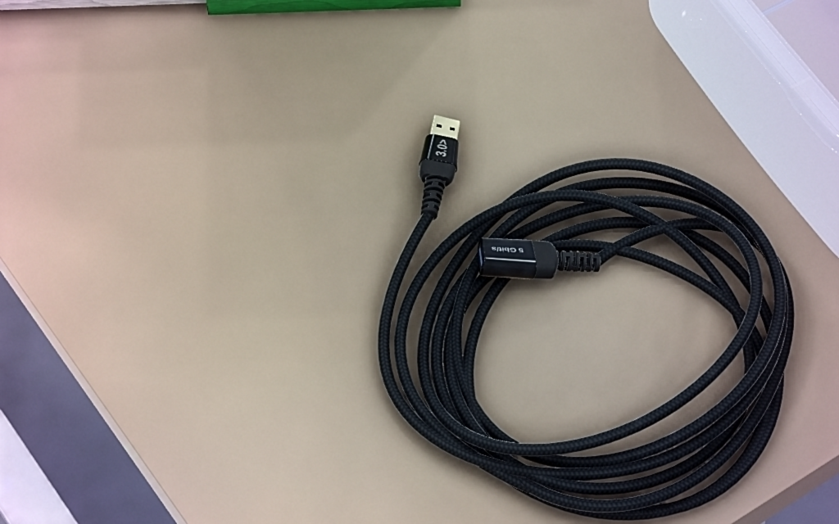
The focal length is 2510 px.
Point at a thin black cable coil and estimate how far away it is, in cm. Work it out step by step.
Location: (456, 428)
Opposite edges: (389, 281), (783, 380)
Size in the image = √((783 - 389)² + (380 - 281)²) = 406 px
Real size ≈ 16.2 cm
Distance = focal length · real size / size in the image = 2510 · 16.2 / 406 = 100.2 cm
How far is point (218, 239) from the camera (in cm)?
103.0
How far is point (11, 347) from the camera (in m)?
2.036
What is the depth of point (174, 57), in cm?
108.2
